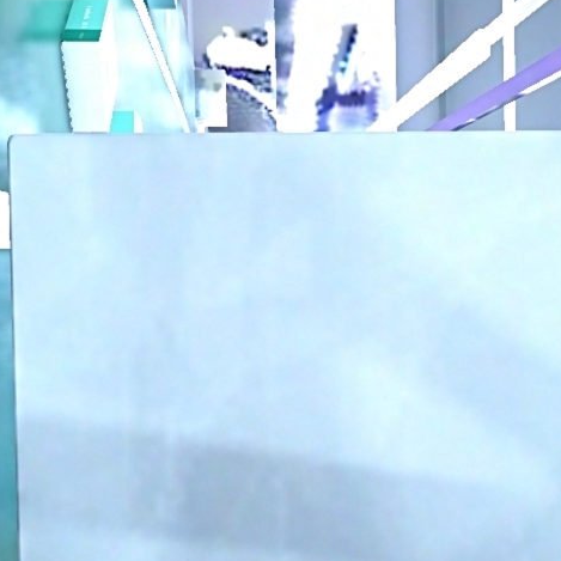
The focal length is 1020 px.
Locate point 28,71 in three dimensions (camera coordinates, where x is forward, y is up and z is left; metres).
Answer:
(0.844, 0.169, 0.202)

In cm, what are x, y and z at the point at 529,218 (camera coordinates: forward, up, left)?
(12.4, 0.8, -3.1)

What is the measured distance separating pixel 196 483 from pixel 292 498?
12 millimetres

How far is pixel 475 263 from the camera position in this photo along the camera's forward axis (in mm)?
124

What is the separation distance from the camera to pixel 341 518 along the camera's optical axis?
0.404 ft

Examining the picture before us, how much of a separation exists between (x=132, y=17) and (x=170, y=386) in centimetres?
170.4

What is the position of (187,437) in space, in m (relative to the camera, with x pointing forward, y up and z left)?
(0.122, -0.019, 0.011)

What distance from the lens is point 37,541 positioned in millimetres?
122

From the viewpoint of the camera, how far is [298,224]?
0.123 meters

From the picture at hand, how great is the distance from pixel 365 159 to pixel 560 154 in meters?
0.025

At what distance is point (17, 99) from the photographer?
799 mm

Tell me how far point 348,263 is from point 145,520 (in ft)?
0.128

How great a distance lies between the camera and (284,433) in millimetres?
123

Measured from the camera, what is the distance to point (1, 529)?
703 millimetres

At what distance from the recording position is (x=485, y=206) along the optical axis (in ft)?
0.406

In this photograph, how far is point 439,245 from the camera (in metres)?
0.124
